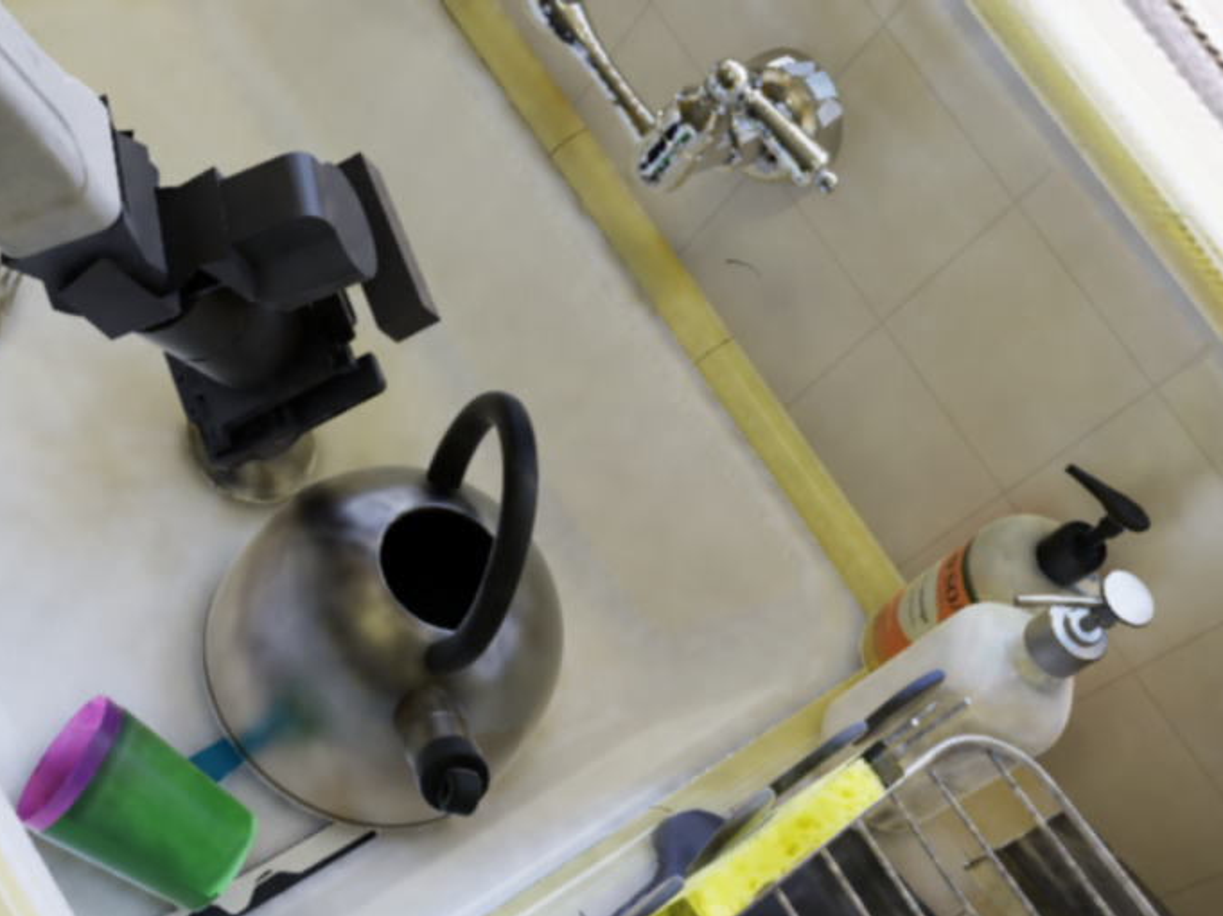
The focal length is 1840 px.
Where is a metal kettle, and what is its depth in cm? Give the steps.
Location: (351, 598)
Endpoints: (224, 733), (546, 562)
Span in pixels = √((546 − 224)² + (733 − 562)²) = 365 px
Physical span ≈ 19.5 cm
Distance from the camera = focal length × physical span ÷ span in pixels = 1840 × 19.5 ÷ 365 = 98.3 cm
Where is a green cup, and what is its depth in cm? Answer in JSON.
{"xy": [67, 766], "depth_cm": 94.6}
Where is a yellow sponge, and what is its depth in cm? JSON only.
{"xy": [771, 839], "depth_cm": 69.6}
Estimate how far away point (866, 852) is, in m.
0.912
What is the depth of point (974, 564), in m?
0.898
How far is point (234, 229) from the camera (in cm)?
82.3
